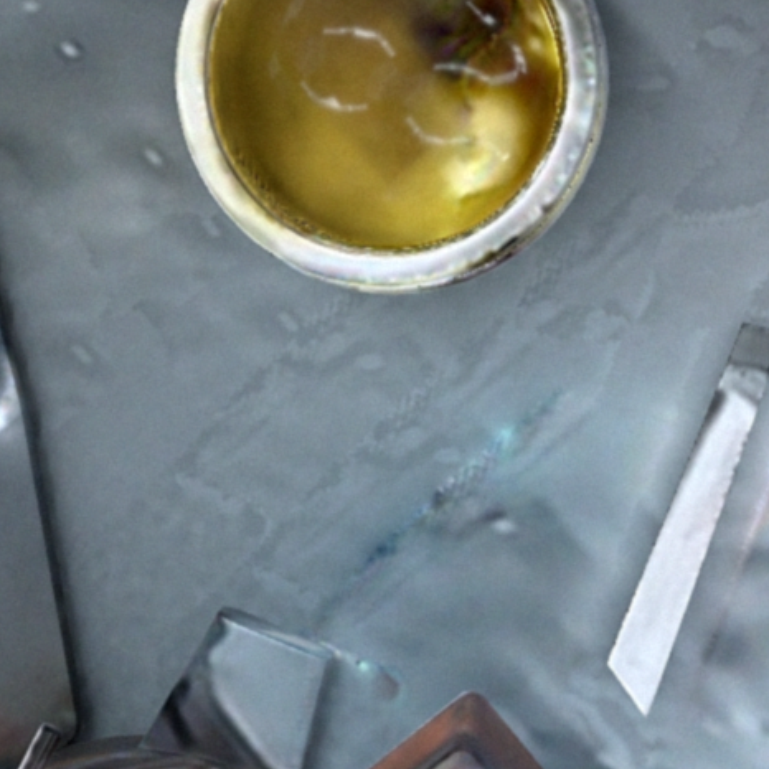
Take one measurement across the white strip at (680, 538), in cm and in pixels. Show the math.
Real size ≈ 10.9 cm
Edges: (627, 689), (757, 326)
Size in pixels = √((757 - 627)² + (689 - 326)²) = 386 px
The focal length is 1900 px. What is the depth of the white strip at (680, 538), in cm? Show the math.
Depth = focal length · real size / size in pixels = 1900 · 10.9 / 386 = 53.7 cm
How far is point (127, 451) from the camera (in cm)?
54.1
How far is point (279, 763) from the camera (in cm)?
52.7
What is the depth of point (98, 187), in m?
0.539
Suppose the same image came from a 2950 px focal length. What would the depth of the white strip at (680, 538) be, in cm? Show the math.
Depth = focal length · real size / size in pixels = 2950 · 10.9 / 386 = 83.3 cm
